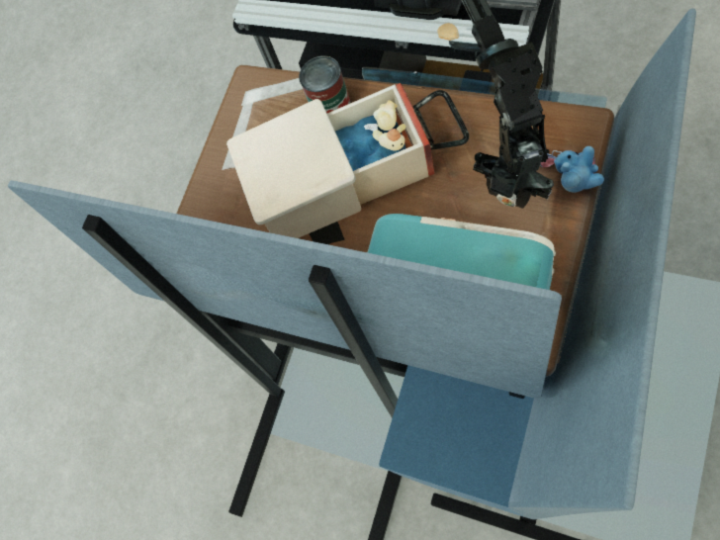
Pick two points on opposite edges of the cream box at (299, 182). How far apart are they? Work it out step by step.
Real span: about 14.9 cm
Edge pixels: (249, 206), (348, 161)
Span in pixels = sqrt((348 - 249)^2 + (206 - 161)^2) = 109 px
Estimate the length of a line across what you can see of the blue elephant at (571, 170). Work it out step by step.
Real span: about 5.9 cm
Edge pixels: (565, 151), (578, 191)
Span in pixels = sqrt((578 - 565)^2 + (191 - 151)^2) = 42 px
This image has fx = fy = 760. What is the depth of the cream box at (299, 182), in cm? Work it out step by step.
Depth = focal length * real span / span in pixels = 760 * 14.9 / 109 = 103.9 cm
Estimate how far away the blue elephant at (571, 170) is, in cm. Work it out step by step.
Depth = focal length * real span / span in pixels = 760 * 5.9 / 42 = 106.8 cm
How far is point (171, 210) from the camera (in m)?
2.01
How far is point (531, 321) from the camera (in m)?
0.78
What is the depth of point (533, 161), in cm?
84.8
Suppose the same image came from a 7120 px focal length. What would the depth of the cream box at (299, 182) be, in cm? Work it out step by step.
Depth = focal length * real span / span in pixels = 7120 * 14.9 / 109 = 973.3 cm
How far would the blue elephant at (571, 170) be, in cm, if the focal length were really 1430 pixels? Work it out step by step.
Depth = focal length * real span / span in pixels = 1430 * 5.9 / 42 = 200.9 cm
